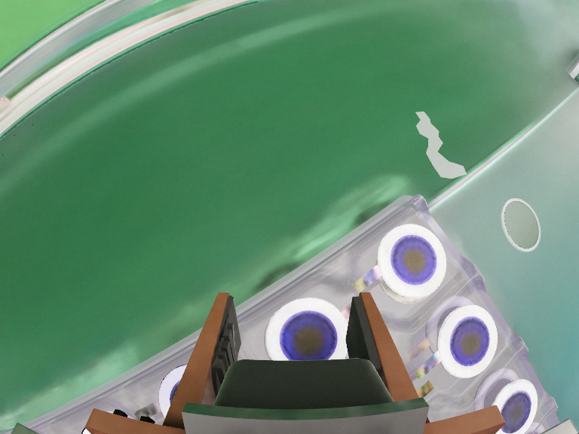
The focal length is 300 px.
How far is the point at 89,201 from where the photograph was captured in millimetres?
202

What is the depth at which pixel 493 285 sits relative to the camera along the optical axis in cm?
17.8

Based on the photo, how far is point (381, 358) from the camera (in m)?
0.080

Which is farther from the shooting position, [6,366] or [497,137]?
[497,137]

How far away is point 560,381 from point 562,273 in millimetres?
93

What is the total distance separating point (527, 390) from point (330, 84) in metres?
0.279

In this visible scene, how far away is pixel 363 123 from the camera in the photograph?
0.748 ft

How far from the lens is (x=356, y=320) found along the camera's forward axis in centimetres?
10.0

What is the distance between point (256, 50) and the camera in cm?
26.3

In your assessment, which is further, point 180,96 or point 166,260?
point 180,96

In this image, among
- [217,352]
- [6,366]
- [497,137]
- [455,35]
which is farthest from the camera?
[455,35]

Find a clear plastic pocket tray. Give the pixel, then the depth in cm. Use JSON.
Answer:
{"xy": [350, 263], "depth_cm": 14.9}

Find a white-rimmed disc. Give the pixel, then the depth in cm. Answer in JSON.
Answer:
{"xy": [476, 330], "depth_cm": 13.7}

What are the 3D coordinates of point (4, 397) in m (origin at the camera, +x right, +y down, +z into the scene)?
(-0.243, 0.154, 0.136)

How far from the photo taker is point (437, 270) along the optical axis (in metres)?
0.150

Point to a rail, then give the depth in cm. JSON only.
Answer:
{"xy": [197, 10], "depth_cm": 27.3}

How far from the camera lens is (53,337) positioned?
0.529 feet

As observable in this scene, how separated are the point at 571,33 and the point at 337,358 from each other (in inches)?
32.73

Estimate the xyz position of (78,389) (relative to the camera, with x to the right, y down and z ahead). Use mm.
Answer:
(-150, 123, 148)

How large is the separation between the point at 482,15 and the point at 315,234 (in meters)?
0.458
